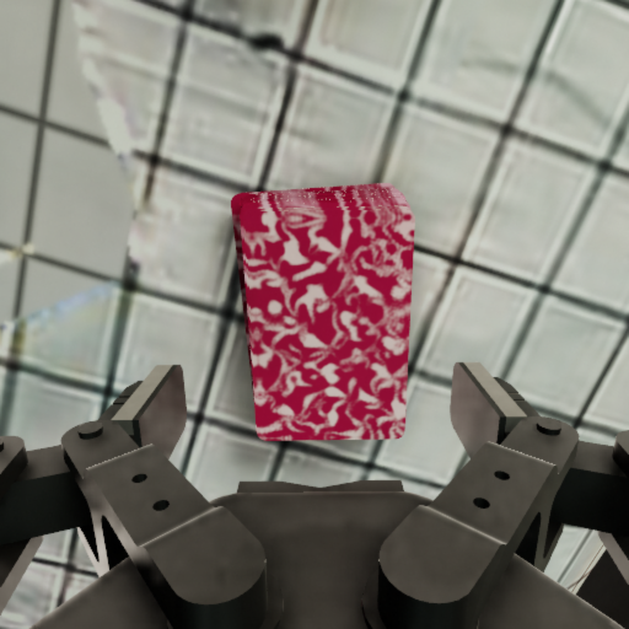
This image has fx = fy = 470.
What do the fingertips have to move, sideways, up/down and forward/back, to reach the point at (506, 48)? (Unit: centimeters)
6.4 centimeters right, 10.7 centimeters up and 3.5 centimeters forward in the hand's frame.

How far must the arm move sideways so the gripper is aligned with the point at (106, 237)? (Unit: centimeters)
Probably 8.0 centimeters left.

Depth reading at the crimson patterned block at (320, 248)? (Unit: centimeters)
About 16.0 centimeters.

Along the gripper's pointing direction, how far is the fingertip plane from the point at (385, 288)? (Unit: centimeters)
1.8 centimeters along the approach axis.

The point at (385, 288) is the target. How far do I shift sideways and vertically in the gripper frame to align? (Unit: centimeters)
To line the gripper up with the point at (385, 288) in its own frame, it should move 2.4 centimeters right and 2.8 centimeters up.

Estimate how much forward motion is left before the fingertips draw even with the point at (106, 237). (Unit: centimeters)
3.5 centimeters more.

